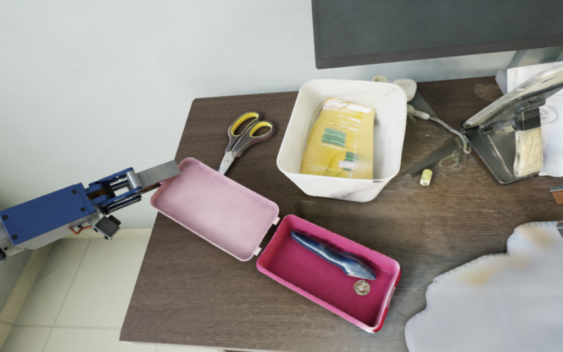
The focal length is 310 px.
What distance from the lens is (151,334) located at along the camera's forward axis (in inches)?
15.58

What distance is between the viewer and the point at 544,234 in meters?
0.390

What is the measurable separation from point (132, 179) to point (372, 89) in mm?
365

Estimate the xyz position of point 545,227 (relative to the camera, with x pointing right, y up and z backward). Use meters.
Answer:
(0.333, -0.065, -0.395)

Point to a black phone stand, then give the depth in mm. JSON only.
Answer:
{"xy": [523, 154], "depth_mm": 414}

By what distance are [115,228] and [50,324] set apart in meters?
1.174

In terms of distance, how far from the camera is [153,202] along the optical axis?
0.440 m

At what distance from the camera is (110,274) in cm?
129.4

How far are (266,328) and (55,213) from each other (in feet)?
0.910

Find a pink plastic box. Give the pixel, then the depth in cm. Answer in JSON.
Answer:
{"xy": [335, 296], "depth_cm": 38.5}

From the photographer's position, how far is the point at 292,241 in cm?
43.6

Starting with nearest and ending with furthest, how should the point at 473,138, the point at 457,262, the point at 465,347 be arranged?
the point at 465,347
the point at 457,262
the point at 473,138

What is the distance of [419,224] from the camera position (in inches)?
16.91

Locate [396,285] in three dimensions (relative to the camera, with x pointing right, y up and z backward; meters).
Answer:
(0.132, -0.127, -0.360)

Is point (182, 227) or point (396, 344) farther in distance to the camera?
point (182, 227)

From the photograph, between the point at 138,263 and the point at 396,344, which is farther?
the point at 138,263

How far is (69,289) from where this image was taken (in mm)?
1281

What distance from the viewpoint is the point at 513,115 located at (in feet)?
1.450

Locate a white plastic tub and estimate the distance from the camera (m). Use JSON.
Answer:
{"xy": [304, 114], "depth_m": 0.497}

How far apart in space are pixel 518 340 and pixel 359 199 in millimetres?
229
